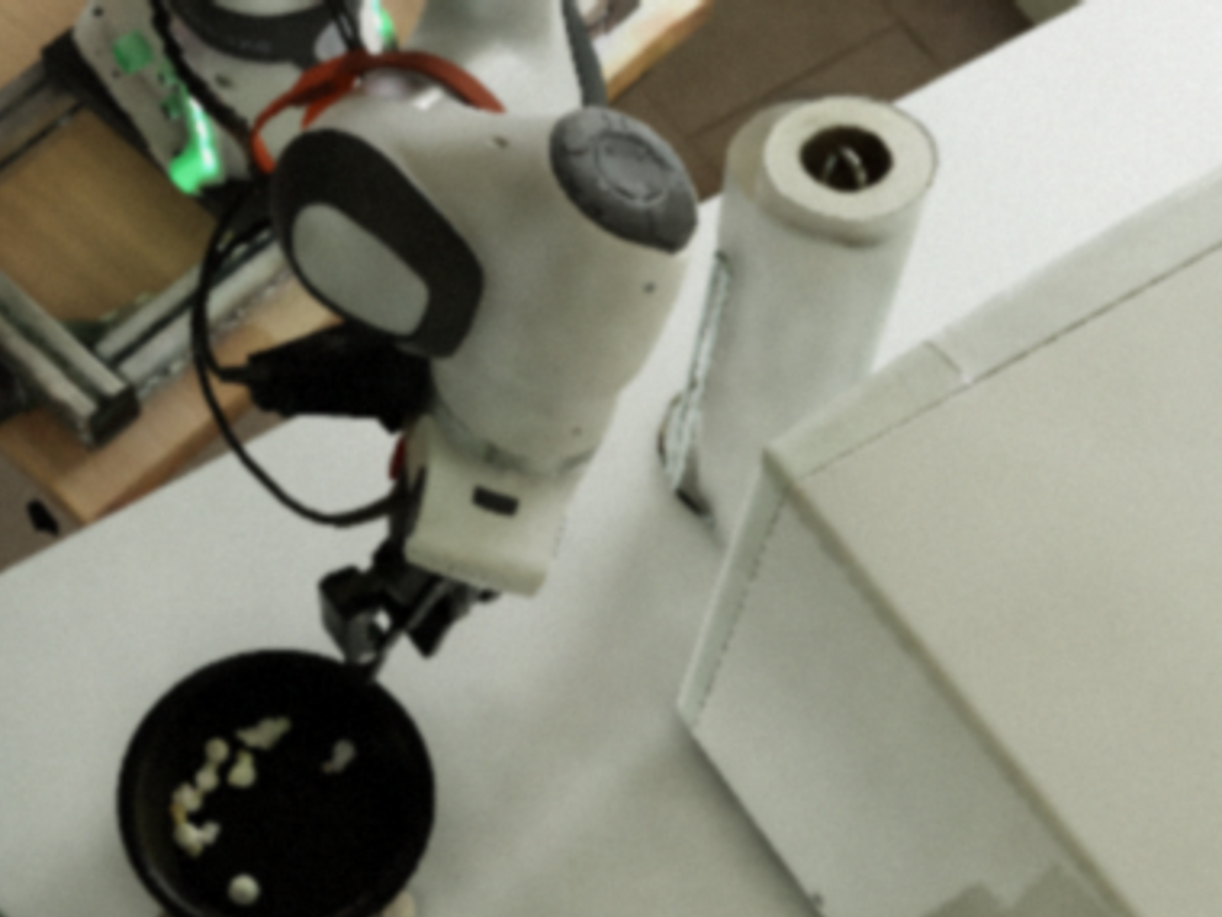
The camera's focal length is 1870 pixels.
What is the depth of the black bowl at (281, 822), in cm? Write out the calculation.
Actual size: about 18.0 cm
Edge pixels: (115, 801), (434, 801)
Apparent size = 434 - 115 = 319 px
Depth = focal length * actual size / apparent size = 1870 * 18.0 / 319 = 105.5 cm
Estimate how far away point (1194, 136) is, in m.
1.301
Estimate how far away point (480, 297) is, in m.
0.778
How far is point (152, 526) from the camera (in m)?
1.194
